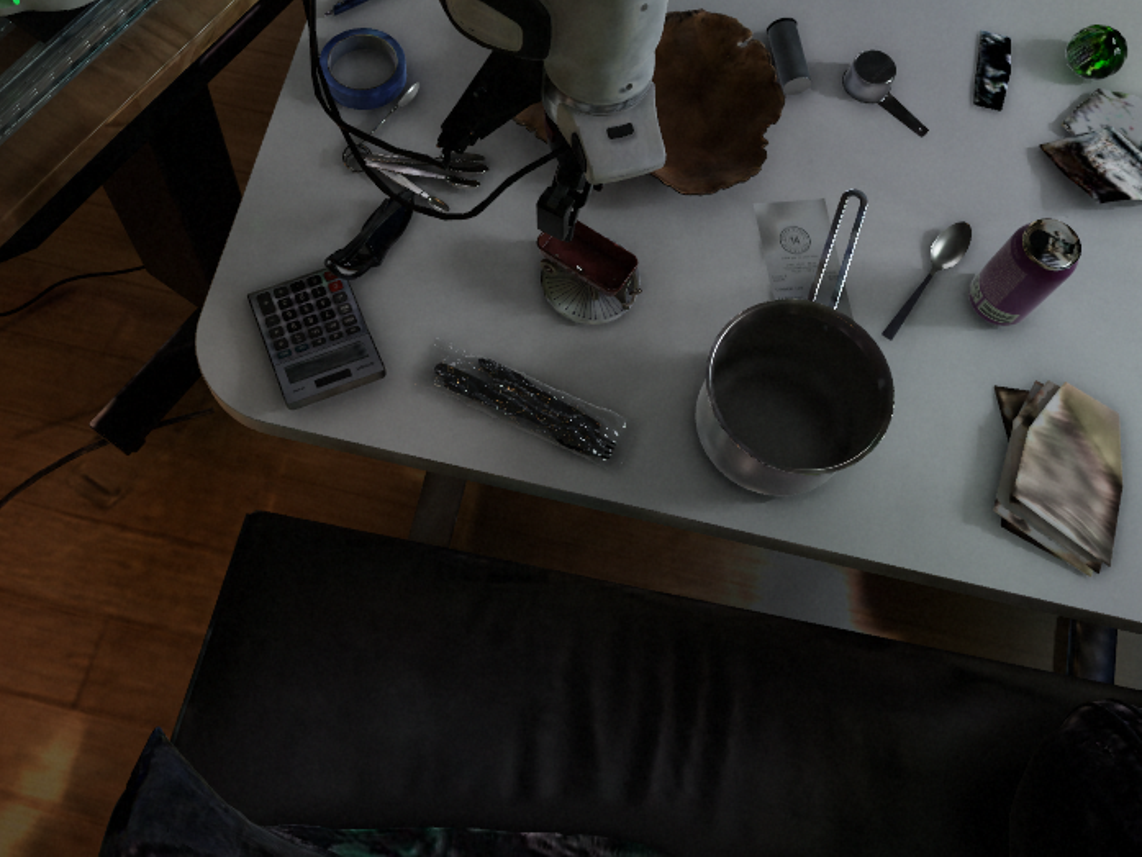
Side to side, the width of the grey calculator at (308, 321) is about 10 centimetres.
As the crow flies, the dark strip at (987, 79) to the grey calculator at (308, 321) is 82 centimetres.
